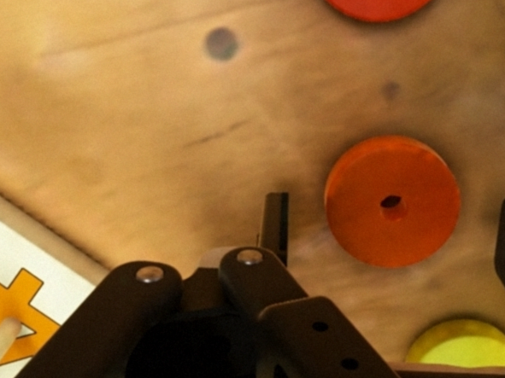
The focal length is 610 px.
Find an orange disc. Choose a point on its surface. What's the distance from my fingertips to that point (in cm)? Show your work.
Where the fingertips would meet: pixel (390, 220), depth ≈ 16.9 cm
Orange disc: pixel (425, 232), depth ≈ 17.2 cm
Ahead = object depth − fingertip depth = 17.2 − 16.9 = 0.3 cm
Right of the fingertips ≈ 1.0 cm
Down from the fingertips ≈ 0.4 cm
Distance = √(ahead² + right² + down²) = √(0.3² + 1.0² + 0.4²) = 1.1 cm
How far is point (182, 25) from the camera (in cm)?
16.8
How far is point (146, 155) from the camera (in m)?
0.178
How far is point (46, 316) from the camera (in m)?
0.178
